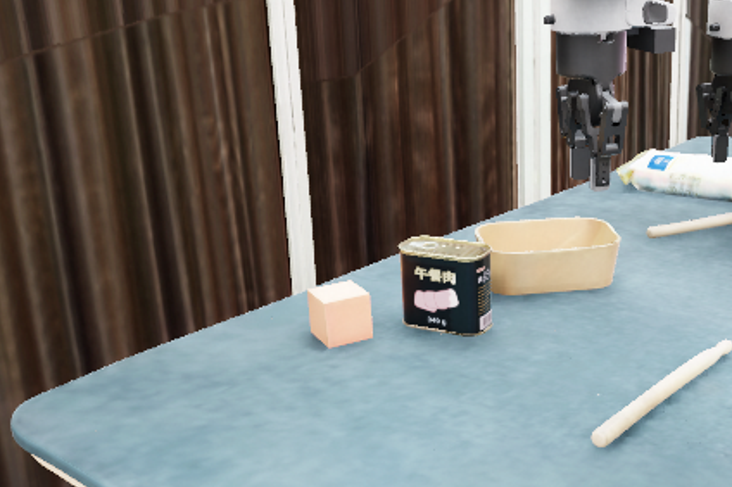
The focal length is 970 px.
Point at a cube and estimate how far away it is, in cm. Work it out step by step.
Pixel: (339, 303)
Endpoints: (333, 283), (346, 343)
Size in the image = √((346 − 333)² + (343 − 283)²) = 61 px
Actual size ≈ 6.7 cm
Distance from the camera = focal length × actual size ÷ size in the image = 970 × 6.7 ÷ 61 = 106.5 cm
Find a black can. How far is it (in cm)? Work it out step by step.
Pixel: (444, 290)
Endpoints: (445, 238), (445, 332)
Size in the image = 332 − 238 = 94 px
Actual size ≈ 10.2 cm
Distance from the camera = focal length × actual size ÷ size in the image = 970 × 10.2 ÷ 94 = 105.3 cm
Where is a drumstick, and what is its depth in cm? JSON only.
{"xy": [624, 417], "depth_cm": 81.6}
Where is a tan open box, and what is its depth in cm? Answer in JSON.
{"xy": [558, 268], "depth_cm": 111.2}
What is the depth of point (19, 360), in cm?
107.4
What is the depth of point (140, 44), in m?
1.057
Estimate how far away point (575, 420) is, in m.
0.843
